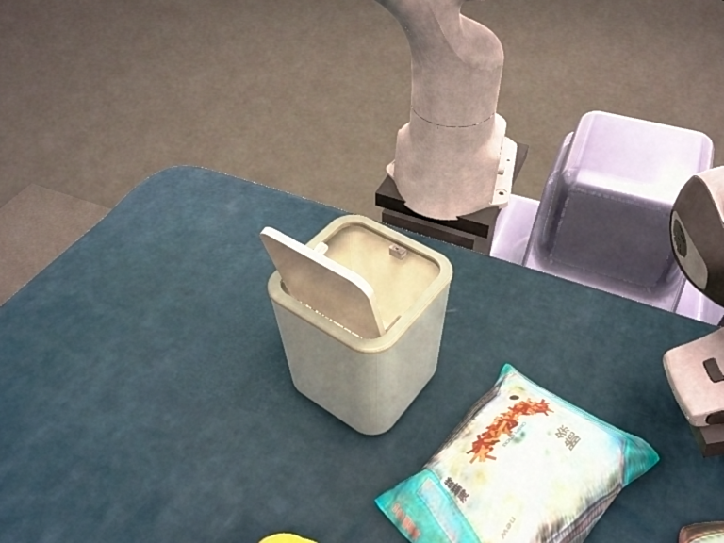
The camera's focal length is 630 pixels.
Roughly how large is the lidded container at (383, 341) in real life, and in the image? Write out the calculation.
Actual size ≈ 22.7 cm
Edges: (350, 214), (383, 432)
Size in pixels = √((383 - 350)² + (432 - 214)²) = 220 px
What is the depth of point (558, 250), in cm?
101.2
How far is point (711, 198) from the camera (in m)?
0.475
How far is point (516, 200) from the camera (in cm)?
146.5
